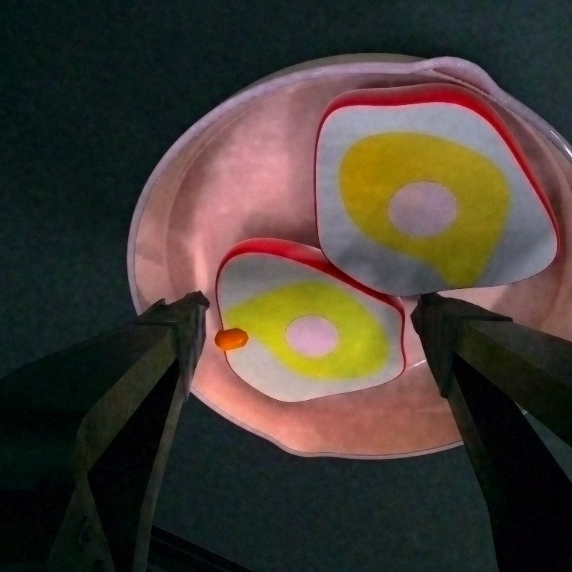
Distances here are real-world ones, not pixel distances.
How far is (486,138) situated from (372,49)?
0.041 metres

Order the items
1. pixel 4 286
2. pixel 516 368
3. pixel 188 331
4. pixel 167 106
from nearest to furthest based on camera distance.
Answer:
pixel 516 368, pixel 188 331, pixel 167 106, pixel 4 286

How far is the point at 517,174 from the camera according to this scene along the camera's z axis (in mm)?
106

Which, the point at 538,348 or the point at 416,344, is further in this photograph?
the point at 416,344

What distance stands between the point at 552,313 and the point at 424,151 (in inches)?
2.53

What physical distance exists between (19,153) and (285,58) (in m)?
0.095

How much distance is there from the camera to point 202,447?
0.754 feet

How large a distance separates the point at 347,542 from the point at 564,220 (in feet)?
0.616

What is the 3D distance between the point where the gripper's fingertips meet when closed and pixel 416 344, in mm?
41

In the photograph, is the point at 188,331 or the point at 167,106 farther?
the point at 167,106

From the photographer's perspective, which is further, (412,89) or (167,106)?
(167,106)

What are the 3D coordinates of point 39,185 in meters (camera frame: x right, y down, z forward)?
(-0.083, -0.034, 0.171)

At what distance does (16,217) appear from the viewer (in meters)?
0.181

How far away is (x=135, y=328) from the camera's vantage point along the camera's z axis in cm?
11.4

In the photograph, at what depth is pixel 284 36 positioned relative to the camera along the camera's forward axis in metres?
0.128

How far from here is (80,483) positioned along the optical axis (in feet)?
0.242

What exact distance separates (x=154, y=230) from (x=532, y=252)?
9.4 cm

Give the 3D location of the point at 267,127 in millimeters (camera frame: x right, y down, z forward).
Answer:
(-5, -40, 129)

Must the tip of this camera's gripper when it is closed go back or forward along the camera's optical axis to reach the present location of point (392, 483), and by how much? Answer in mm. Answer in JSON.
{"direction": "forward", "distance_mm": 63}

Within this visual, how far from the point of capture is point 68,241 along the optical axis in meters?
0.181

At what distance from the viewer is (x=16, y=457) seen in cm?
7.1

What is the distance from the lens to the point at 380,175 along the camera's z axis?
0.370ft

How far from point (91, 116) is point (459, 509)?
20.4 cm

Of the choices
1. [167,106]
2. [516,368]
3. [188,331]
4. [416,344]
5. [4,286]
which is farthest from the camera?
[4,286]

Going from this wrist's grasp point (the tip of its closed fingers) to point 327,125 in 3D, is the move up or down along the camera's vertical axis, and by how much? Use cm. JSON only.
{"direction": "up", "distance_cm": 3.9}

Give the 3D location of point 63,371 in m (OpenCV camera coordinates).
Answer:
(-0.039, 0.015, 0.089)

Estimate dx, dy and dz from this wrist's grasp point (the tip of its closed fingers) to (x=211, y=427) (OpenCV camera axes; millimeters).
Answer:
(-40, 56, 70)
